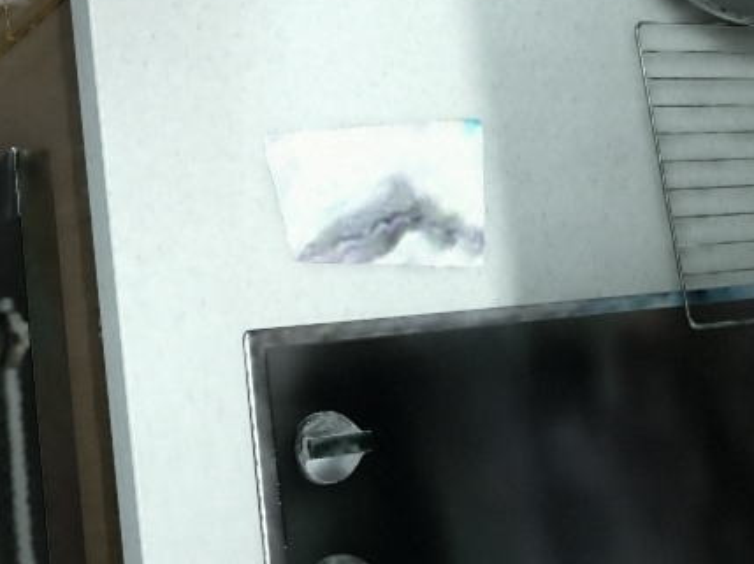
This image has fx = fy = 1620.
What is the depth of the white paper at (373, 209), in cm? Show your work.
Real span ≈ 8.4 cm
Edge pixels: (372, 126), (375, 263)
Apparent span = √((375 - 372)² + (263 - 126)²) = 137 px
Distance = focal length × real span / apparent span = 1620 × 8.4 / 137 = 99.3 cm
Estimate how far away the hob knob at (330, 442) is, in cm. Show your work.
Real span ≈ 4.0 cm
Edge pixels: (301, 474), (350, 421)
Apparent span = √((350 - 301)² + (474 - 421)²) = 72 px
Distance = focal length × real span / apparent span = 1620 × 4.0 / 72 = 90.0 cm
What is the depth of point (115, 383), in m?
0.885
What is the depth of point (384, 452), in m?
0.946
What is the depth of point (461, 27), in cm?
106.0
